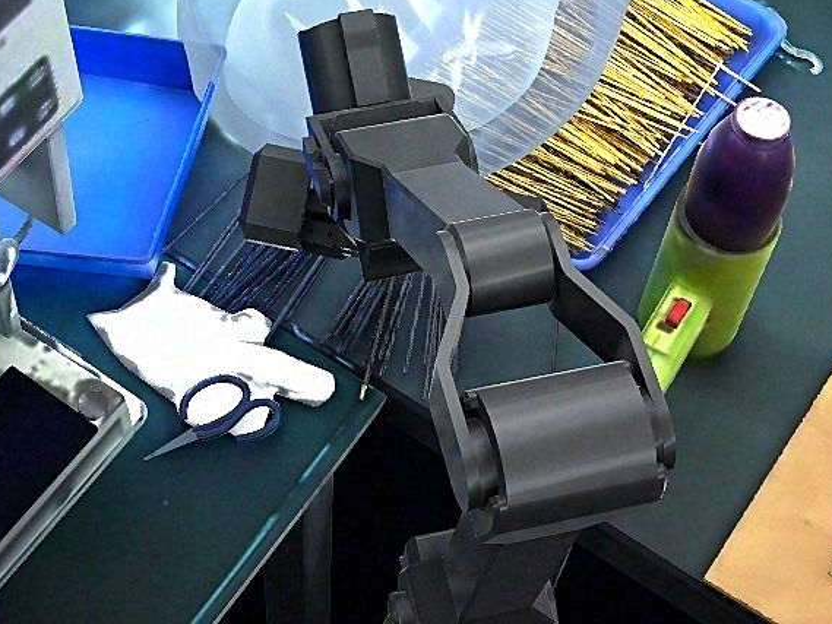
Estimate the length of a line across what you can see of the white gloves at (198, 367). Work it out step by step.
Actual size ~ 8.5 cm
Edges: (171, 400), (249, 308)
Apparent size = sqrt((249 - 171)**2 + (400 - 308)**2) = 121 px
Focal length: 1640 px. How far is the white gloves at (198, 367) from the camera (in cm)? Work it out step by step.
Depth = focal length * actual size / apparent size = 1640 * 8.5 / 121 = 115.2 cm
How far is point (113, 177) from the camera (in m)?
1.19
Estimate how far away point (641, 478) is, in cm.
61.8
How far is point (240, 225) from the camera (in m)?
1.03
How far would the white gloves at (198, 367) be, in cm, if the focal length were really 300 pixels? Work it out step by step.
Depth = focal length * actual size / apparent size = 300 * 8.5 / 121 = 21.1 cm
